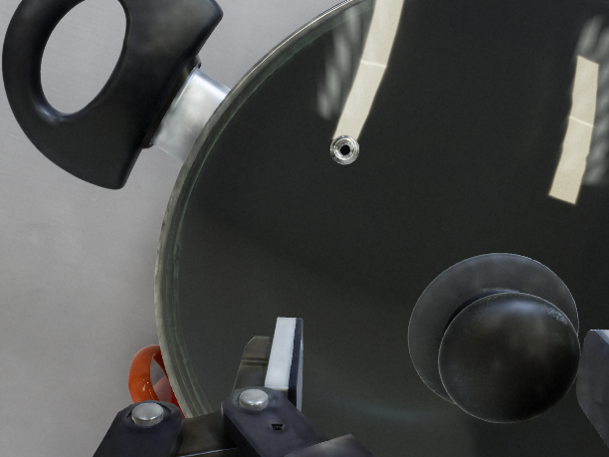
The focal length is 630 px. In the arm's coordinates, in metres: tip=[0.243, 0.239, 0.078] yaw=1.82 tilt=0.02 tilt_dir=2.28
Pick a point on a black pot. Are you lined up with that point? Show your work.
Black pot: pixel (97, 153)
Spot straight below the gripper: (407, 280)
Offset right in the image ≈ -0.111 m
Offset up in the image ≈ 0.037 m
Image right, in the arm's axes = (cos(yaw), sin(yaw)) = (cos(1.82), sin(1.82)) = (-0.247, 0.969)
Image up, in the arm's axes = (-sin(yaw), cos(yaw)) = (-0.969, -0.247)
Move = offset right · image right + offset up · image up = -0.111 · (-0.247, 0.969) + 0.037 · (-0.969, -0.247) = (-0.008, -0.117) m
Target = tip + move = (0.243, 0.239) + (-0.008, -0.117) = (0.235, 0.122) m
Length of the move = √((-0.008)² + (-0.117)²) = 0.117 m
Lined up (within 0.02 m)? 0.117 ≥ 0.02, so no
